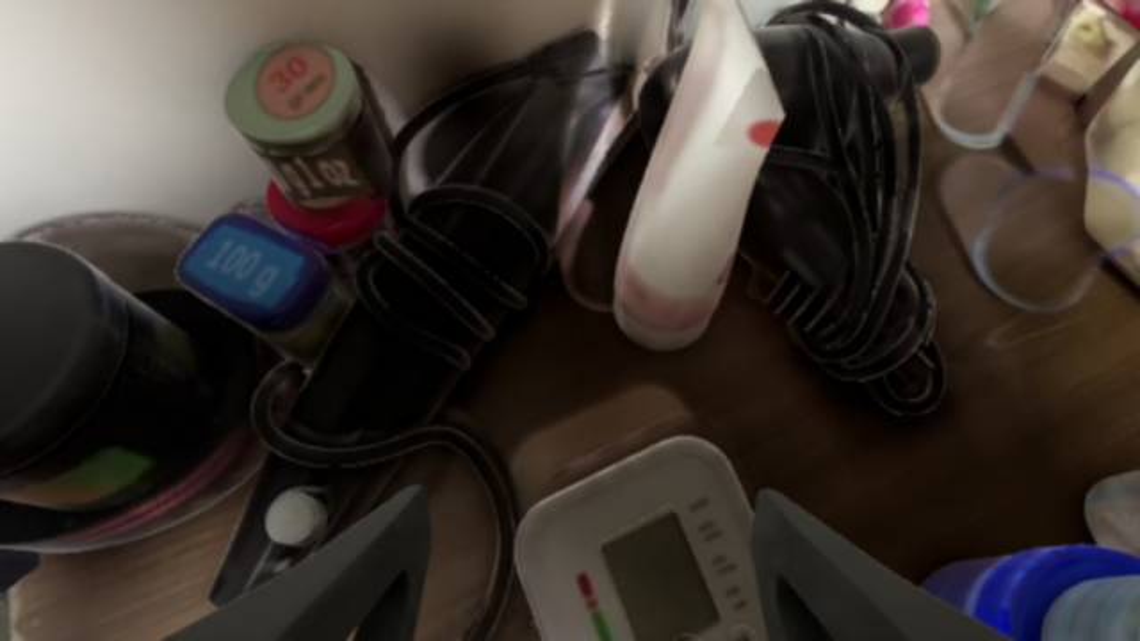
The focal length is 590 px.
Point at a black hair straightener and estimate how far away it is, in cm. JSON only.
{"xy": [579, 121], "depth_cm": 32.6}
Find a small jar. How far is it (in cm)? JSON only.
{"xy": [339, 180], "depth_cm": 24.5}
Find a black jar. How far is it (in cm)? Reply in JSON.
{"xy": [154, 381], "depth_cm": 22.1}
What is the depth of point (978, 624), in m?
0.06
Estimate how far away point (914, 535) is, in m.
0.27
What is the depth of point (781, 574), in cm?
9.6
